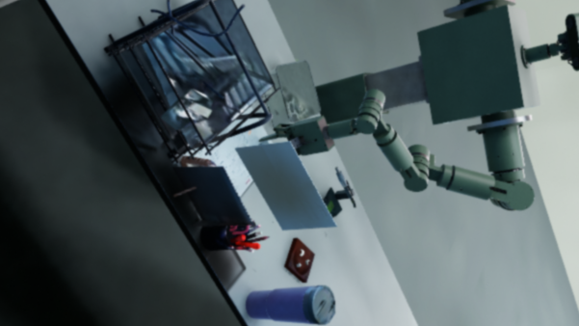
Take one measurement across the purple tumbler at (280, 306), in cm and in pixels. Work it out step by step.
Actual span ≈ 8.7 cm
Edges: (280, 288), (280, 321)
Span in the image = 321 - 288 = 33 px
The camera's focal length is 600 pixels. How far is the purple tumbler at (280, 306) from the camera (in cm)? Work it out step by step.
Depth = focal length * actual span / span in the image = 600 * 8.7 / 33 = 158.2 cm
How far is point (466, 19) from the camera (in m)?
1.78
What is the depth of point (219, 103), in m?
1.43
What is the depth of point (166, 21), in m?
1.32
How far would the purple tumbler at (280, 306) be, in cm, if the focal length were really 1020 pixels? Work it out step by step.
Depth = focal length * actual span / span in the image = 1020 * 8.7 / 33 = 268.9 cm
